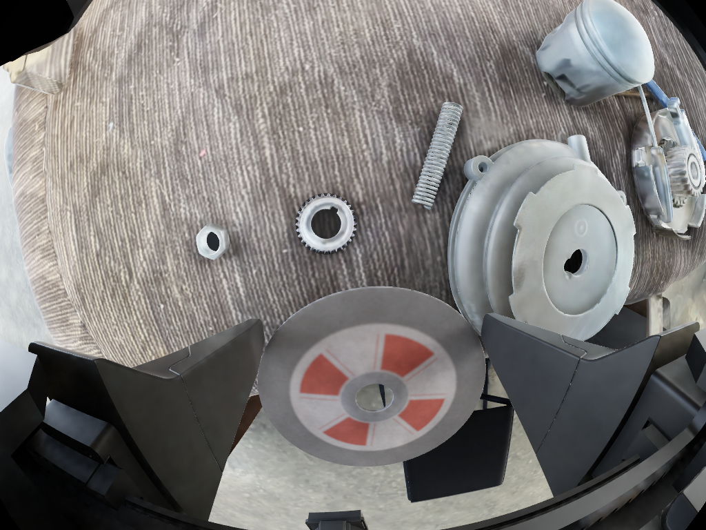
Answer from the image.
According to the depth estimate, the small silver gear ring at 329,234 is 16.3 cm from the camera.
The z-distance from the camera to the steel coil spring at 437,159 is 14.9 cm.
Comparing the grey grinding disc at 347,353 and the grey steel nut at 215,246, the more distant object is the grey steel nut.
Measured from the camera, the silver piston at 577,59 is 10.7 cm away.
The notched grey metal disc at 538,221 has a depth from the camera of 12.4 cm.
